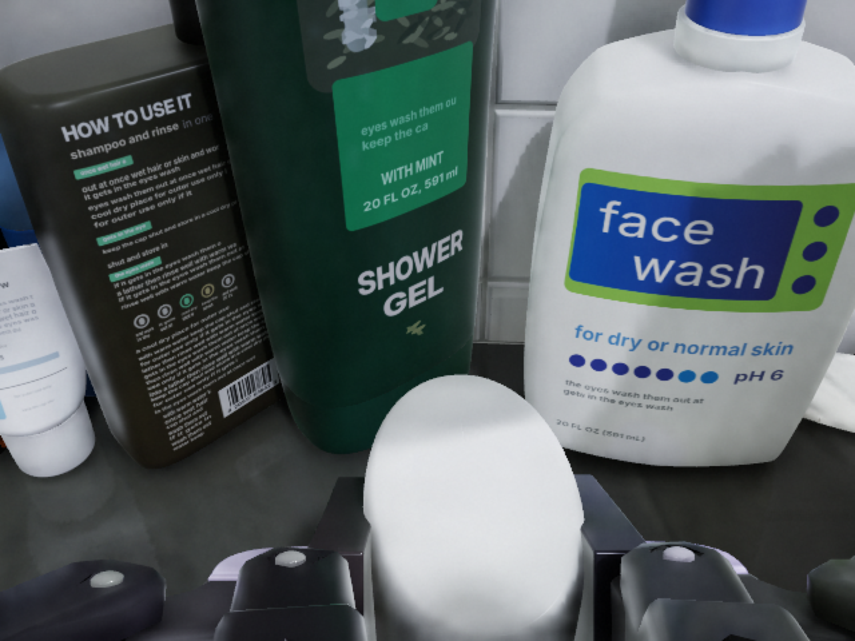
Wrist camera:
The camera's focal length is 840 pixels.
The fingertips would come level with the dark green bottle at [386, 225] after a forward move of 112 millimeters.
Measured at the fingertips, my distance to the white pump bottle at [675, 164] is 131 millimeters.
Compared with the fingertips, the dark green bottle at [386, 225] sits off to the side by 18 millimeters to the left.
